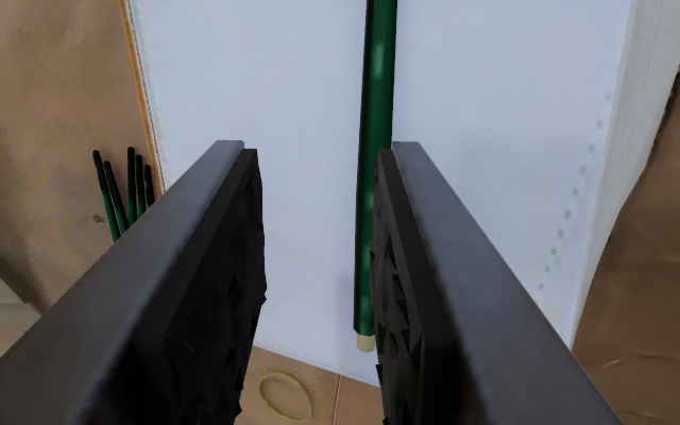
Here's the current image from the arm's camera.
distance from camera to the point at (607, 404)?
Answer: 2.8 centimetres
Which object has the greater depth, the stick @ (111, 210) or the point at (487, 210)?
Answer: the stick @ (111, 210)
Looking at this photo, what's the depth of the point at (524, 227)?
Answer: 10.1 centimetres
Depth reading at the point at (565, 39)?
Answer: 8.5 centimetres
distance camera the point at (352, 122)
Answer: 10.9 centimetres
